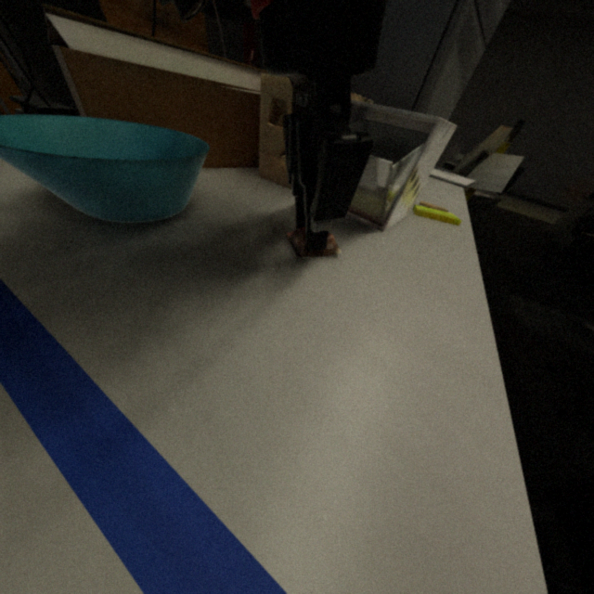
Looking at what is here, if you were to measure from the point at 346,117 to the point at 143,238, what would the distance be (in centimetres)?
20.2

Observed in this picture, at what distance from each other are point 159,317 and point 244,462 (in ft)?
0.340

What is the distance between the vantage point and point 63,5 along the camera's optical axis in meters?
0.830

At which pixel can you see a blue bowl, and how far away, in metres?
(70, 148), 0.219 metres

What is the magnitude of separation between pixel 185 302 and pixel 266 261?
0.278ft

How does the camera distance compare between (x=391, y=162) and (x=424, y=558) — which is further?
(x=391, y=162)

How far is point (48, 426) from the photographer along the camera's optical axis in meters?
0.087

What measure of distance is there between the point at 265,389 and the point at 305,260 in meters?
0.139

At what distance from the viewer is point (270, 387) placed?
11.4cm

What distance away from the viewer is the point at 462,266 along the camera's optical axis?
0.261 metres

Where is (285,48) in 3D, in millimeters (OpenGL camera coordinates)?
(-6, 137, -109)

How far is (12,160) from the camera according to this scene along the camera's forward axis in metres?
0.140

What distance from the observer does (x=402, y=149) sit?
297 mm

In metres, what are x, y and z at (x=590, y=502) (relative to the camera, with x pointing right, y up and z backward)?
(0.179, -0.125, -0.120)

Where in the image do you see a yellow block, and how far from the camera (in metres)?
[437, 214], 0.378 metres

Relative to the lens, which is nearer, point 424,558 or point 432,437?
point 424,558

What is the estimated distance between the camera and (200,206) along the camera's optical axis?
0.262m

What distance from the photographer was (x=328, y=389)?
11.9 centimetres

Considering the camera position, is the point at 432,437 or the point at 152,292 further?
the point at 152,292
